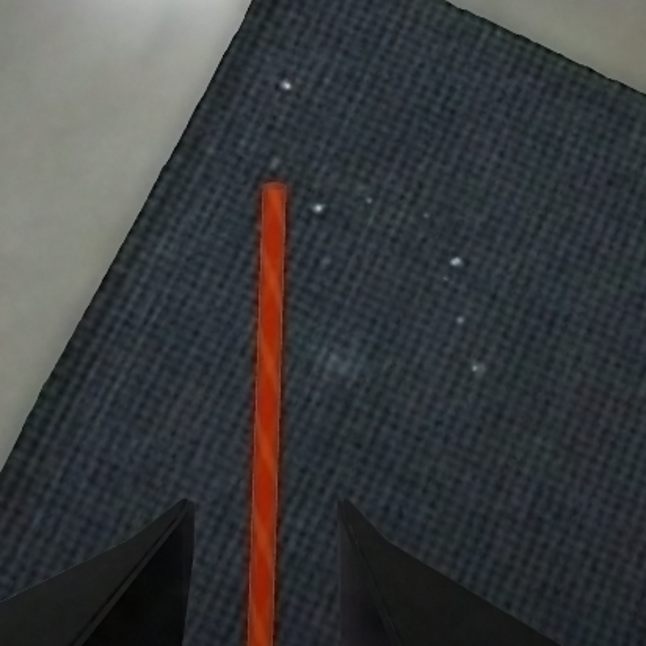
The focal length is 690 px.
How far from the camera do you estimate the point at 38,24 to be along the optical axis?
0.810 ft

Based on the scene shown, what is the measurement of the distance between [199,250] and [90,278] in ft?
0.130

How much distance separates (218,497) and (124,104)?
143 mm

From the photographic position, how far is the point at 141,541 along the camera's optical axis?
0.116 m

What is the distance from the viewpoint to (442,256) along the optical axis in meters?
0.242

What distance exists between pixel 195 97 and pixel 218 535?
154 mm

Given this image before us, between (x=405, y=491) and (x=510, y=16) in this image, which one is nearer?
(x=405, y=491)

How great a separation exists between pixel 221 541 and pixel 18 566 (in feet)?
0.217

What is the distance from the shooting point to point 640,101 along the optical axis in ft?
0.833

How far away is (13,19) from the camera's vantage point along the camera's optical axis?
0.247 m

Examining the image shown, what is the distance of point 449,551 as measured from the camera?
0.230 m

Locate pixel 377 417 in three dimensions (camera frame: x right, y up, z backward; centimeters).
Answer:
(1.8, -3.2, -23.4)

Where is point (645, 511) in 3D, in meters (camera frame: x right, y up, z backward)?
(0.108, -0.064, -0.235)

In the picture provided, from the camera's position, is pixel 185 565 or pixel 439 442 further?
pixel 439 442

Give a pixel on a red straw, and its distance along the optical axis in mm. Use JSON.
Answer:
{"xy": [273, 262], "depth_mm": 230}

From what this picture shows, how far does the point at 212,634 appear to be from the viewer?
22.2cm

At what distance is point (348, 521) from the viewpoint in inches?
5.10
